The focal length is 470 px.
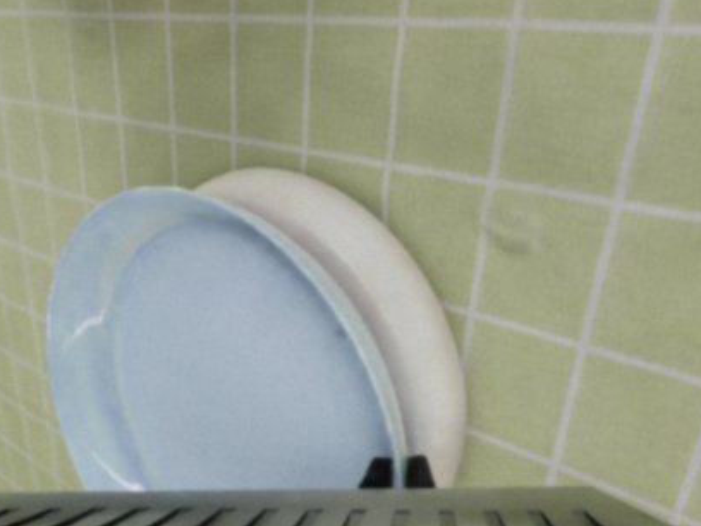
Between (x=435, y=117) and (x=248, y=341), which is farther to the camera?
(x=248, y=341)

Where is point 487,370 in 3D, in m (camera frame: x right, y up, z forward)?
(0.051, -0.039, 0.165)

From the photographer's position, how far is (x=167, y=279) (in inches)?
8.17

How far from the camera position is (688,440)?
5.12 inches

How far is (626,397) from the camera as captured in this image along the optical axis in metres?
0.138

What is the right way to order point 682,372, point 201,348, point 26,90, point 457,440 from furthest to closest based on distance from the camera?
point 26,90
point 201,348
point 457,440
point 682,372

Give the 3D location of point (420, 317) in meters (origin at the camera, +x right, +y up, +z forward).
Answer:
(0.025, -0.019, 0.163)

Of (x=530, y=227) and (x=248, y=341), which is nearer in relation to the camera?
(x=530, y=227)

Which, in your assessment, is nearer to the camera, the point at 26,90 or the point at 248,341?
the point at 248,341

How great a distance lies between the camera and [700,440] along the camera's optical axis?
0.420 feet

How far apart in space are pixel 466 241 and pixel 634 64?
73mm

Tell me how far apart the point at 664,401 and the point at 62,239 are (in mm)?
329

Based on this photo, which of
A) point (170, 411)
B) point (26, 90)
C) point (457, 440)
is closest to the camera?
point (457, 440)

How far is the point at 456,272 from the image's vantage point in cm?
16.4

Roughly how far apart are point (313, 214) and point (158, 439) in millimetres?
139

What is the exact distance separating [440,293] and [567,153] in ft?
0.215

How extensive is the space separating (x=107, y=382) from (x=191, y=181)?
0.348 ft

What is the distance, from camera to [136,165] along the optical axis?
254mm

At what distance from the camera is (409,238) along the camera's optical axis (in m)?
0.172

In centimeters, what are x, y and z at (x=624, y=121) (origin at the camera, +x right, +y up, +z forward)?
(7.8, 4.0, 12.2)

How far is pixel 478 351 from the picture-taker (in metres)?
0.165

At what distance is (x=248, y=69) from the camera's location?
0.198 meters

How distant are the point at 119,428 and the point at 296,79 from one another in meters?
0.188
